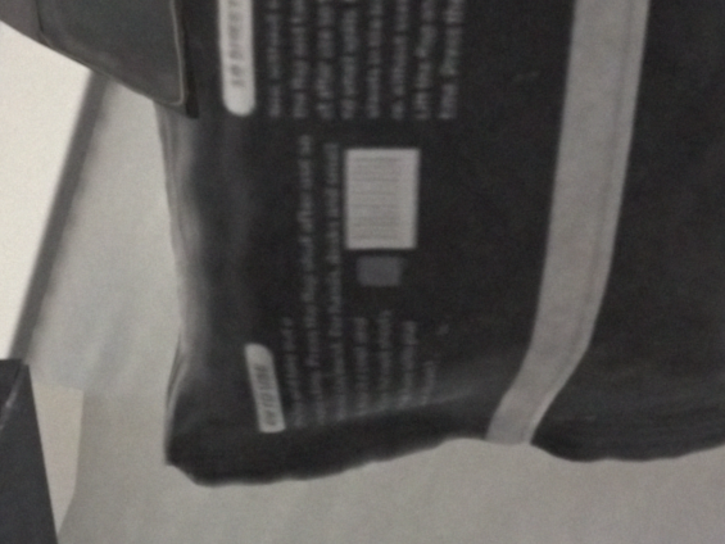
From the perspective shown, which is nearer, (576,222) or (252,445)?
(576,222)

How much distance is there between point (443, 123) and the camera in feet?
0.49

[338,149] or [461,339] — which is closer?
[338,149]

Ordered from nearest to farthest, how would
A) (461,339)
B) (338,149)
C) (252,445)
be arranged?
1. (338,149)
2. (461,339)
3. (252,445)

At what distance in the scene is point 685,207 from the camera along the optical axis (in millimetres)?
159

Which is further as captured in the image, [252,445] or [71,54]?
[252,445]

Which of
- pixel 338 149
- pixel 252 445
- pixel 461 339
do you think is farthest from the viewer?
pixel 252 445

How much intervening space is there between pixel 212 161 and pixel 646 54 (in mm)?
47

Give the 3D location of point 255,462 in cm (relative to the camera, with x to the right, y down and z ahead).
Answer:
(-1.5, 2.7, 20.7)

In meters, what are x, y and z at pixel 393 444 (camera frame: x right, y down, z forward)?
(0.004, 0.025, 0.211)

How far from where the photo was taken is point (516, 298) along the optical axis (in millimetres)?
168

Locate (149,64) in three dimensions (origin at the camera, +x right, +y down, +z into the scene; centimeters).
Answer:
(-2.2, -2.2, 15.2)

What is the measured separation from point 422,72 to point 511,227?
23 millimetres

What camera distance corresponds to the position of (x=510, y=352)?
178 millimetres

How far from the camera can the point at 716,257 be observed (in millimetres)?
166

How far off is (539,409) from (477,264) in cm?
4.6

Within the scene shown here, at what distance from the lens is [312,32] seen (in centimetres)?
14.2

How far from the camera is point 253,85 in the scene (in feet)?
0.48

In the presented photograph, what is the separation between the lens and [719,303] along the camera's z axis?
0.17 meters

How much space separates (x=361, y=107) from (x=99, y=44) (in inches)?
1.19

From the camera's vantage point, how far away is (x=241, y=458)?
0.21 meters

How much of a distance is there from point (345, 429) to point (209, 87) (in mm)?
70

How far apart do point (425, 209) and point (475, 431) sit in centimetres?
6.4
